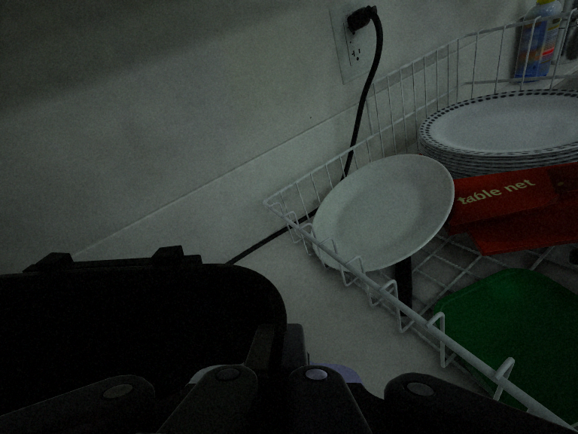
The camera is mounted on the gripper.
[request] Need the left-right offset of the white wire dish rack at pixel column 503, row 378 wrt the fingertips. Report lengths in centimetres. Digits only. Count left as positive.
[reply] -13.3
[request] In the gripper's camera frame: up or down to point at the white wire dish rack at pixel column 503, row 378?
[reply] down
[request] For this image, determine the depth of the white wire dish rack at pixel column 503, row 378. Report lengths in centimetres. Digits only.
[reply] 15.5
